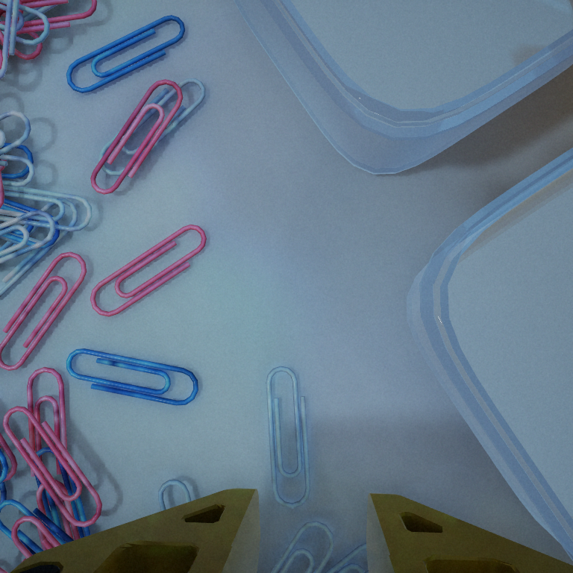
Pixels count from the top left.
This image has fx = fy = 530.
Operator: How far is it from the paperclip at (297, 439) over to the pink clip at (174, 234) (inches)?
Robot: 2.1
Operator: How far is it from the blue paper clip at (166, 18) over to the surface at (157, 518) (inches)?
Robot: 4.3
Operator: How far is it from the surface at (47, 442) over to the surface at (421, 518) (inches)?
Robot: 3.2
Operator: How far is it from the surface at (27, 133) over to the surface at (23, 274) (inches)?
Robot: 1.3
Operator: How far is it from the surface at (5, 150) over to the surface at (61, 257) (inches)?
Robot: 1.1
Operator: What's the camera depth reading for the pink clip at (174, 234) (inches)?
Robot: 4.8
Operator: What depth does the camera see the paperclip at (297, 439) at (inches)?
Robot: 4.6
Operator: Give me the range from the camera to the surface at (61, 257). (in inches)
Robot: 4.8
